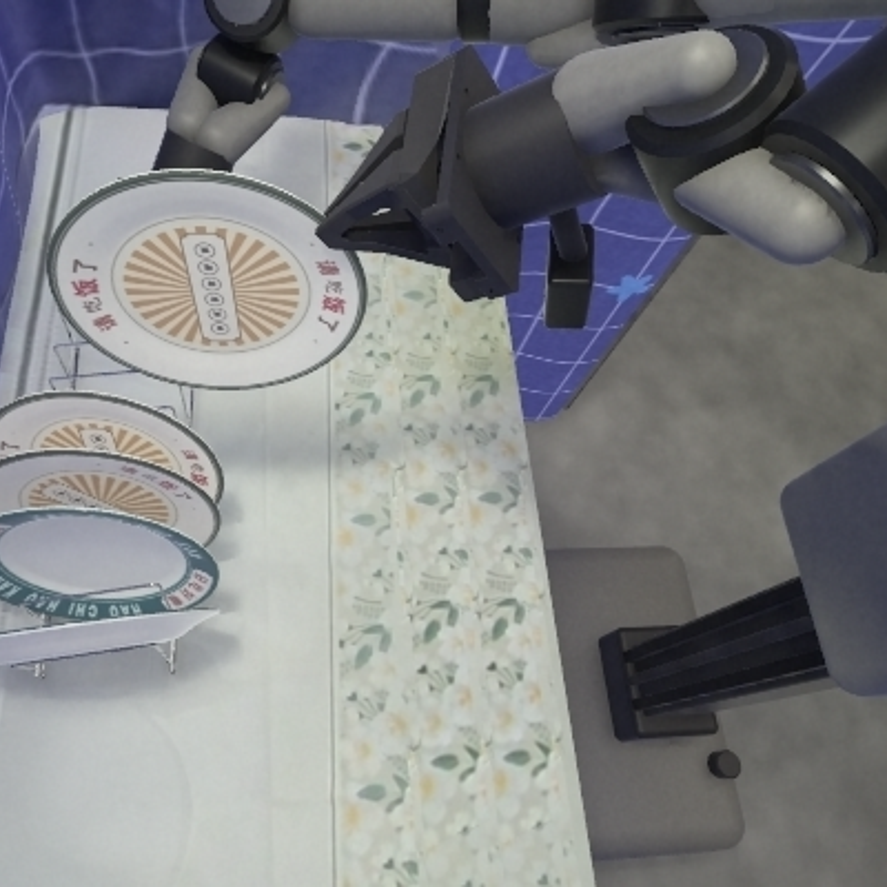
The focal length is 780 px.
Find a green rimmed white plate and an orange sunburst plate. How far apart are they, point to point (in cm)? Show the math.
Green rimmed white plate: pixel (125, 635), depth ~ 49.4 cm
Orange sunburst plate: pixel (240, 291), depth ~ 45.7 cm
Difference across the image ~ 22.5 cm
Depth difference = 49.4 - 45.7 = 3.7 cm
Distance = sqrt(difference across the image**2 + depth difference**2) = sqrt(22.5**2 + 3.7**2) = 22.8 cm
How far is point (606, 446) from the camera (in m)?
1.614
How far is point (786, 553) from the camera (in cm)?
156.1
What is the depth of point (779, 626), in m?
0.804
